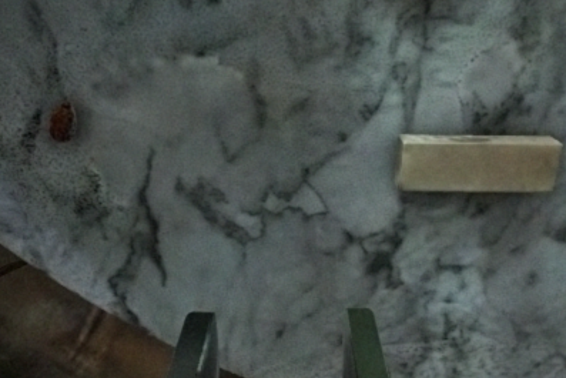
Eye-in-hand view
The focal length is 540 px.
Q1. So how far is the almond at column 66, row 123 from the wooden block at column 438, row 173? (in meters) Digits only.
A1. 0.181

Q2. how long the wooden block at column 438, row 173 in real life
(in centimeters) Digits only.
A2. 7.7

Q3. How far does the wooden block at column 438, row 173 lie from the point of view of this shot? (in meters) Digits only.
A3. 0.261

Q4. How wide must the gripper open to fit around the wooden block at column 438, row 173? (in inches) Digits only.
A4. 1.1

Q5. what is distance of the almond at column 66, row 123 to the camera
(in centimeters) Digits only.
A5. 26.0

